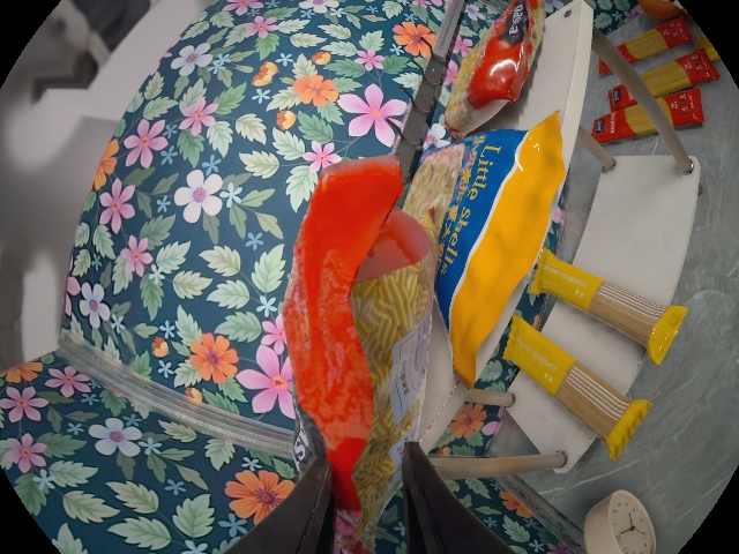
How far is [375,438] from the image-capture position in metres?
0.096

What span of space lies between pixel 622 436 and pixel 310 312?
1.274 feet

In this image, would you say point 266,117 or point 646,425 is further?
point 266,117

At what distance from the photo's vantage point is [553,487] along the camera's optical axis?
12.49 inches

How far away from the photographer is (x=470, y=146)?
0.200 metres

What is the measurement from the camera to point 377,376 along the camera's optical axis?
87 mm

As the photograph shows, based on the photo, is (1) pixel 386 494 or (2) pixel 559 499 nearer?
(1) pixel 386 494

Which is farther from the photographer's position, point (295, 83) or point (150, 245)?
point (295, 83)

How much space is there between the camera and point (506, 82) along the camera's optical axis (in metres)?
0.170

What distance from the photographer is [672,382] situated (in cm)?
20.8

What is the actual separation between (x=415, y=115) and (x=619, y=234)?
1.287ft

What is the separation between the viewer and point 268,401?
433mm

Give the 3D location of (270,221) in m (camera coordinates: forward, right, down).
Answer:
(0.423, -0.155, -0.088)

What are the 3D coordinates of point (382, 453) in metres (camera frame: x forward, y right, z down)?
(0.106, 0.006, 0.075)

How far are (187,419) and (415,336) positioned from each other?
47.4cm

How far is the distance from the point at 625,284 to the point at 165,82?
2.770 feet

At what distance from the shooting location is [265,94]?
406 mm
